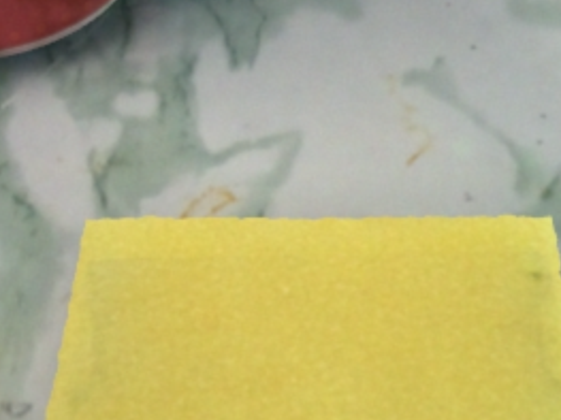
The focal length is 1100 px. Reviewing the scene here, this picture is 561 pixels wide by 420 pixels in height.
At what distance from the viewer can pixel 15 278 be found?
17.9 cm

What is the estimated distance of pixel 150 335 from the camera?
14.6 centimetres

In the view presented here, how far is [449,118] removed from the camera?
0.199 m

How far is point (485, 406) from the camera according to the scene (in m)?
0.138

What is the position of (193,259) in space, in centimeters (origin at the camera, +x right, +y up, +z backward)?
(-1.2, -0.7, -15.4)

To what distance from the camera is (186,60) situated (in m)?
0.210

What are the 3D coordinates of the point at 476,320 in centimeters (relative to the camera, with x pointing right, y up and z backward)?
(2.6, -1.5, -14.6)

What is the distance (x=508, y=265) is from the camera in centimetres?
15.2

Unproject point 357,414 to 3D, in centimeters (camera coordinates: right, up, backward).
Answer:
(1.0, -2.5, -13.8)

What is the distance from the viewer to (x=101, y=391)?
14.1 centimetres

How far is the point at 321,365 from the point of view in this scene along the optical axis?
0.467 ft

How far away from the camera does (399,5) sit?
0.717 ft
